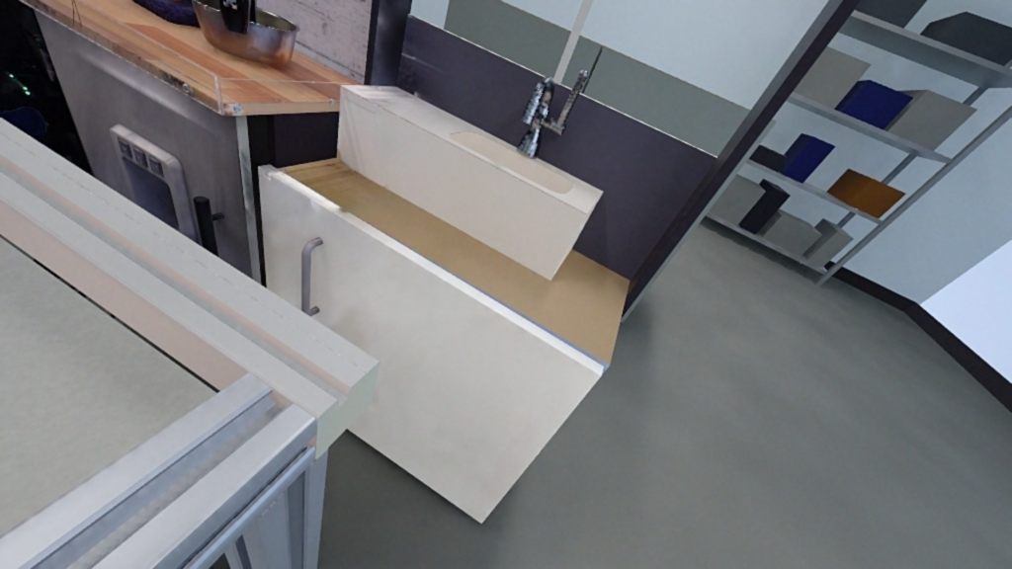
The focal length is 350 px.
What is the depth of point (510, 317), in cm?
36.5
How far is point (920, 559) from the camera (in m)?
0.882
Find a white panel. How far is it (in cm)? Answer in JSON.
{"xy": [446, 353], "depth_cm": 42.4}
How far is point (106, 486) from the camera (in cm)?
11.3
